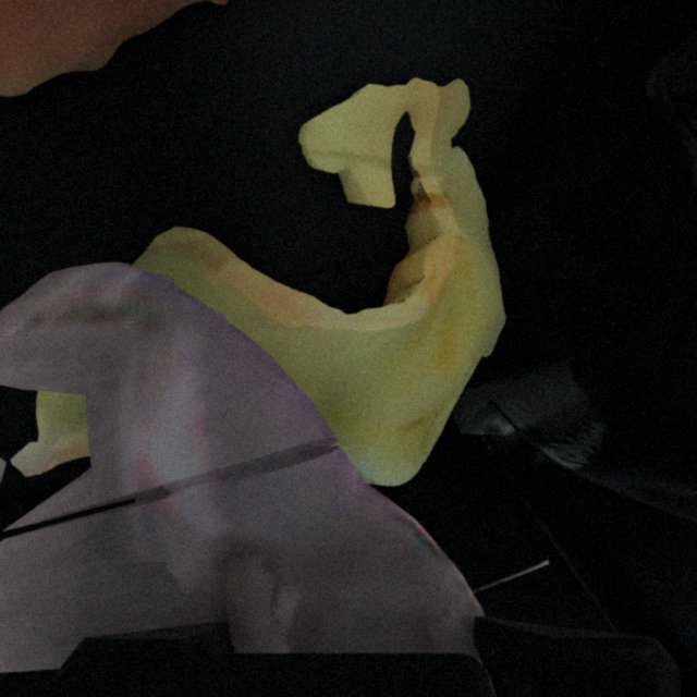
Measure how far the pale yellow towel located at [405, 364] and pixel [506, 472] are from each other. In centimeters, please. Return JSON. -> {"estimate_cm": 26.2}
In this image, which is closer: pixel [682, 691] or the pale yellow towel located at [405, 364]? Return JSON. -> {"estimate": "pale yellow towel located at [405, 364]"}
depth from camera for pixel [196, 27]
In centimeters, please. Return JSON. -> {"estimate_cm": 33.1}
